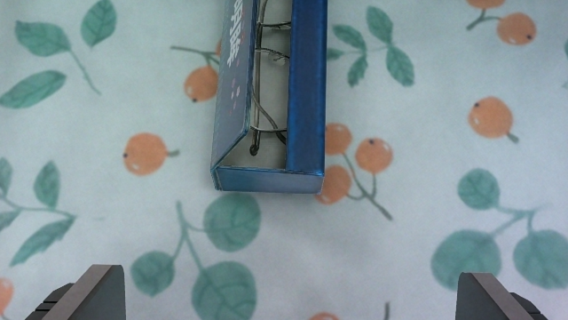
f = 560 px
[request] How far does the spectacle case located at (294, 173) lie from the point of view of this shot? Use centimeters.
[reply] The camera is 27.1 centimeters from the spectacle case located at (294, 173).
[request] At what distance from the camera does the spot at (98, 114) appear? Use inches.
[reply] 12.7 inches or so.
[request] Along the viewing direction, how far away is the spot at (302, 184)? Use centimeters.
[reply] 28.7 centimeters.
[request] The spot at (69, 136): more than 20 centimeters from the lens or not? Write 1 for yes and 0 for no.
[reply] 1
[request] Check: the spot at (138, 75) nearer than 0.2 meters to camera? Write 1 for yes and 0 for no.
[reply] 0
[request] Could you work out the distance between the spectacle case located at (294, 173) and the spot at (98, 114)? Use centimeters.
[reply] Roughly 12.7 centimeters.
